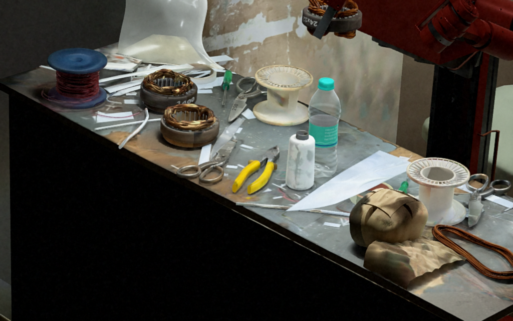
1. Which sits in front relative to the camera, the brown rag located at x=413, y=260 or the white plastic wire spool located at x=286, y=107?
the brown rag
